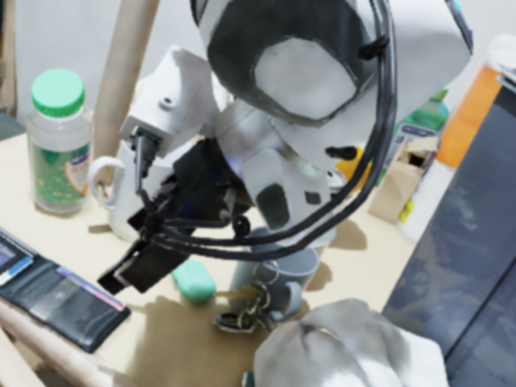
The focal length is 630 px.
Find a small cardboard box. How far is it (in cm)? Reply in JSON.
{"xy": [399, 172], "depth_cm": 96.2}
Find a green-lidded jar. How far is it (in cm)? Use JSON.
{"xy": [67, 184], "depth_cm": 76.7}
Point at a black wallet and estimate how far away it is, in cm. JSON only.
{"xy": [54, 293], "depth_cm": 67.2}
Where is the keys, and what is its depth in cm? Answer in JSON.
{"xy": [246, 325], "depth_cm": 70.4}
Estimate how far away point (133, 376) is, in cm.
62.9
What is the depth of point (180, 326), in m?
0.702
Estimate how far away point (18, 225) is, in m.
0.769
